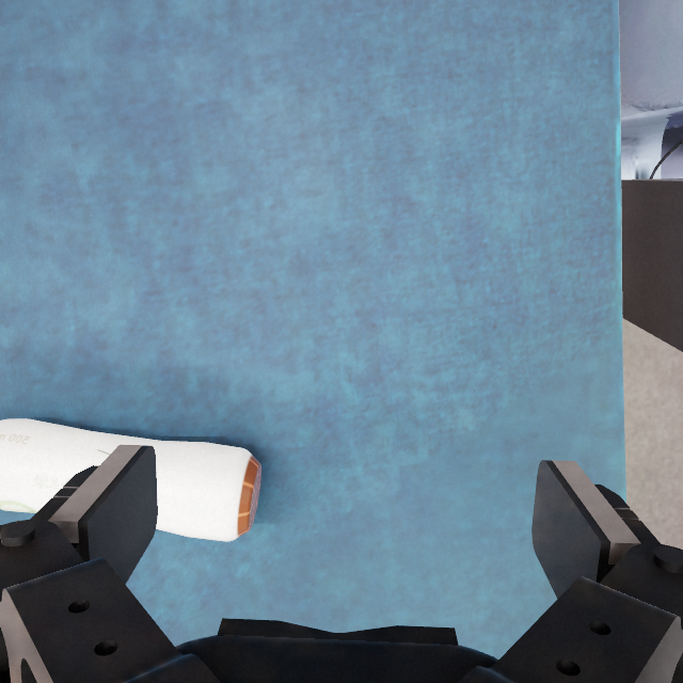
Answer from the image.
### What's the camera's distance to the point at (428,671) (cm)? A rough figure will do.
approx. 8 cm

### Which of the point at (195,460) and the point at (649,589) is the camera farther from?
the point at (195,460)

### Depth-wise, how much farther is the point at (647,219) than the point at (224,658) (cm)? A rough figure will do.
approx. 54 cm

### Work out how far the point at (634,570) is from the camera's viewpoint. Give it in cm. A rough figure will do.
approx. 10 cm

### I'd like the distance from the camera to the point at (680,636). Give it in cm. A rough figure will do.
approx. 8 cm

